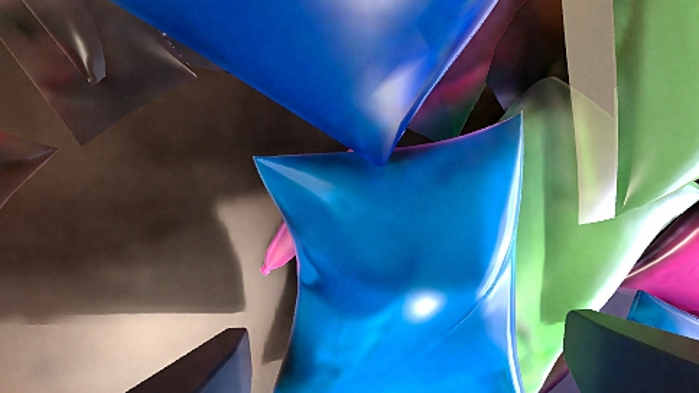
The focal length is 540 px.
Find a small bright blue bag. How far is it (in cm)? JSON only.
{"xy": [448, 283], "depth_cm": 9.3}
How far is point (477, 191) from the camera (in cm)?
9.4
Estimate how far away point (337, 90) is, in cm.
8.7
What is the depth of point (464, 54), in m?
0.102
